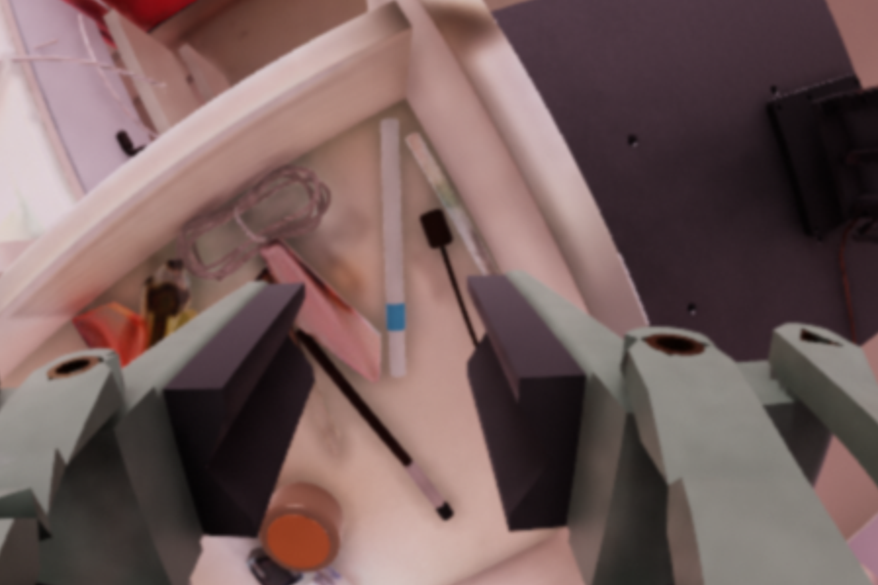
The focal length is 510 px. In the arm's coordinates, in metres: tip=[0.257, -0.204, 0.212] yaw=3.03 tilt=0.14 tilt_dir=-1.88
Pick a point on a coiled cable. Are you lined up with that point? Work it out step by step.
Coiled cable: at (196, 265)
Spot straight below the gripper: (391, 274)
Error right in the picture: about -0.095 m
Error up in the picture: about 0.011 m
Picture right, in the arm's axes = (cos(yaw), sin(yaw)) = (cos(3.03), sin(3.03)) = (-0.994, 0.111)
Picture up, in the arm's axes = (-sin(yaw), cos(yaw)) = (-0.111, -0.994)
Move = error right * picture right + error up * picture up = -0.095 * (-0.994, 0.111) + 0.011 * (-0.111, -0.994) = (0.093, -0.021) m
New position = tip + move = (0.257, -0.204) + (0.093, -0.021) = (0.350, -0.225) m
Length of the move = sqrt(0.093^2 + (-0.021)^2) = 0.095 m
Lined up (within 0.02 m)? 0.095 >= 0.02, so no
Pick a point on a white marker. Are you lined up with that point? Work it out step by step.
White marker: at (392, 212)
Spot straight below the gripper: (391, 274)
Error right in the picture: about 0.001 m
Error up in the picture: about 0.028 m
Picture right, in the arm's axes = (cos(yaw), sin(yaw)) = (cos(3.03), sin(3.03)) = (-0.994, 0.111)
Picture up, in the arm's axes = (-sin(yaw), cos(yaw)) = (-0.111, -0.994)
Move = error right * picture right + error up * picture up = 0.001 * (-0.994, 0.111) + 0.028 * (-0.111, -0.994) = (-0.004, -0.028) m
New position = tip + move = (0.257, -0.204) + (-0.004, -0.028) = (0.253, -0.232) m
Length of the move = sqrt((-0.004)^2 + (-0.028)^2) = 0.028 m
Lined up (within 0.02 m)? 0.028 >= 0.02, so no
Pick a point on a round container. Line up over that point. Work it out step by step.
Round container: at (309, 501)
Spot straight below the gripper: (391, 274)
Error right in the picture: about -0.047 m
Error up in the picture: about -0.110 m
Picture right, in the arm's axes = (cos(yaw), sin(yaw)) = (cos(3.03), sin(3.03)) = (-0.994, 0.111)
Picture up, in the arm's axes = (-sin(yaw), cos(yaw)) = (-0.111, -0.994)
Move = error right * picture right + error up * picture up = -0.047 * (-0.994, 0.111) + (-0.110) * (-0.111, -0.994) = (0.059, 0.104) m
New position = tip + move = (0.257, -0.204) + (0.059, 0.104) = (0.316, -0.100) m
Length of the move = sqrt(0.059^2 + 0.104^2) = 0.120 m
Lined up before moving (within 0.02 m)? 0.120 >= 0.02, so no
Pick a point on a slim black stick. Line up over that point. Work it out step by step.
Slim black stick: at (327, 368)
Spot straight below the gripper: (391, 274)
Error right in the picture: about -0.034 m
Error up in the picture: about -0.045 m
Picture right, in the arm's axes = (cos(yaw), sin(yaw)) = (cos(3.03), sin(3.03)) = (-0.994, 0.111)
Picture up, in the arm's axes = (-sin(yaw), cos(yaw)) = (-0.111, -0.994)
Move = error right * picture right + error up * picture up = -0.034 * (-0.994, 0.111) + (-0.045) * (-0.111, -0.994) = (0.039, 0.041) m
New position = tip + move = (0.257, -0.204) + (0.039, 0.041) = (0.296, -0.163) m
Length of the move = sqrt(0.039^2 + 0.041^2) = 0.057 m
Lined up before moving (within 0.02 m)? 0.057 >= 0.02, so no
